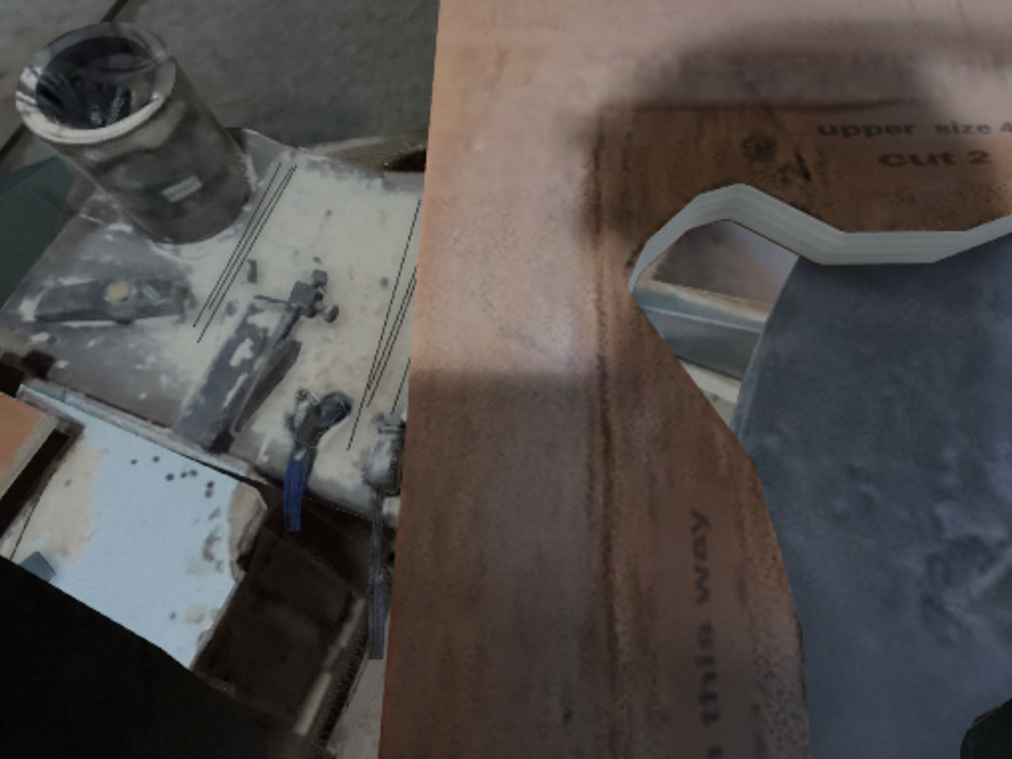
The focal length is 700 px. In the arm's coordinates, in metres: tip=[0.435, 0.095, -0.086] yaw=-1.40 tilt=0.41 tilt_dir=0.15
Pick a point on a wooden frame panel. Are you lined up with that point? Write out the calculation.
Wooden frame panel: at (574, 510)
Spot straight below the gripper: (602, 700)
Error right in the picture: about -0.005 m
Error up in the picture: about 0.025 m
Picture right, in the arm's axes = (cos(yaw), sin(yaw)) = (cos(-1.40), sin(-1.40)) = (0.170, -0.985)
Picture up, in the arm's axes = (-sin(yaw), cos(yaw)) = (0.985, 0.170)
Move = error right * picture right + error up * picture up = -0.005 * (0.170, -0.985) + 0.025 * (0.985, 0.170) = (0.024, 0.009) m
Goal = tip + move = (0.435, 0.095) + (0.024, 0.009) = (0.459, 0.104) m
Length of the move = sqrt(0.024^2 + 0.009^2) = 0.026 m
Lined up (within 0.02 m)? 0.026 >= 0.02, so no
